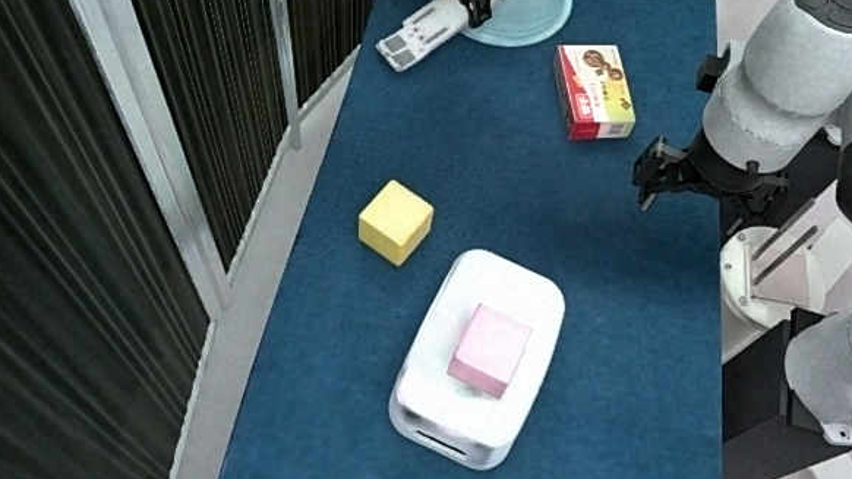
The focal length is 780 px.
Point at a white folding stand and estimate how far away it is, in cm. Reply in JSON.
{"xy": [416, 38], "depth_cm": 121.9}
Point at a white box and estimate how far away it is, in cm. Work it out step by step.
Position in the image: (467, 279)
Endpoints: (436, 450), (522, 268)
Size in pixels = sqrt((522 - 436)^2 + (450 - 268)^2) = 201 px
True size: about 23.9 cm
Distance from the camera = focal length * true size / size in pixels = 780 * 23.9 / 201 = 92.7 cm
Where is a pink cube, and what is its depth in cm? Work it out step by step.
Position in the image: (494, 352)
Endpoints: (472, 386), (507, 315)
Size in pixels = sqrt((507 - 472)^2 + (386 - 315)^2) = 79 px
True size: about 9.4 cm
Distance from the camera = focal length * true size / size in pixels = 780 * 9.4 / 79 = 92.8 cm
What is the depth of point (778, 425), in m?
1.10
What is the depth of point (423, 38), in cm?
121.8
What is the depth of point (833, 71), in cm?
55.9
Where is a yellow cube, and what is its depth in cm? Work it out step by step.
Position in the image: (401, 214)
Endpoints: (374, 250), (414, 195)
Size in pixels = sqrt((414 - 374)^2 + (250 - 195)^2) = 68 px
True size: about 9.5 cm
Distance from the camera = focal length * true size / size in pixels = 780 * 9.5 / 68 = 109.0 cm
